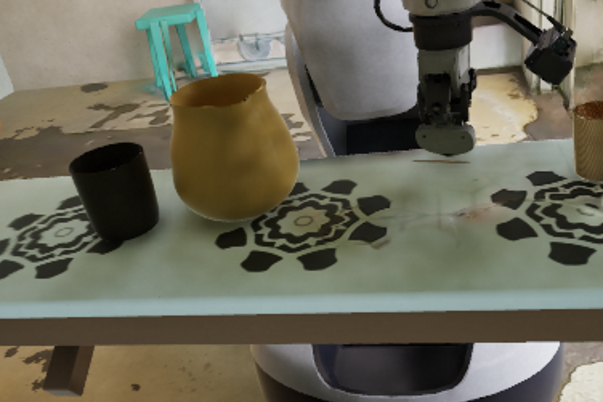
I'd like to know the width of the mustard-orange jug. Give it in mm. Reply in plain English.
The true width of the mustard-orange jug is 120 mm.
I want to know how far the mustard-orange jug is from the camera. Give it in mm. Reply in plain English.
From where the picture was taken, the mustard-orange jug is about 578 mm away.
